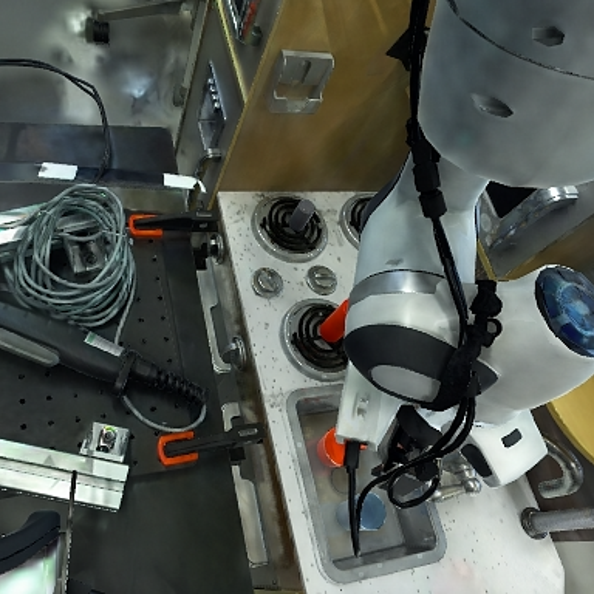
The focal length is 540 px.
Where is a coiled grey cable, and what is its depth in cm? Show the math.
Position in the image: (71, 203)
Edge pixels: (32, 224), (131, 276)
Size in pixels = √((131 - 32)² + (276 - 224)²) = 112 px
Actual size ≈ 11.5 cm
Depth = focal length × actual size / size in pixels = 540 × 11.5 / 112 = 55.4 cm
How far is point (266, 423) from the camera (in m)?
0.748
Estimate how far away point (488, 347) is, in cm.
35.9
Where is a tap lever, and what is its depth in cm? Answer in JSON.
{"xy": [472, 491], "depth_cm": 71.2}
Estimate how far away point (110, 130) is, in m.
0.714
